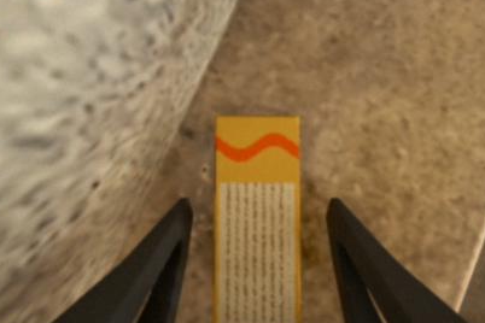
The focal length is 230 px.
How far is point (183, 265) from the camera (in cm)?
9.0
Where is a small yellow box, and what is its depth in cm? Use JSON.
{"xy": [249, 248], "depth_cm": 8.3}
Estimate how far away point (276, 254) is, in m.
0.08
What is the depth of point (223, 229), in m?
0.08
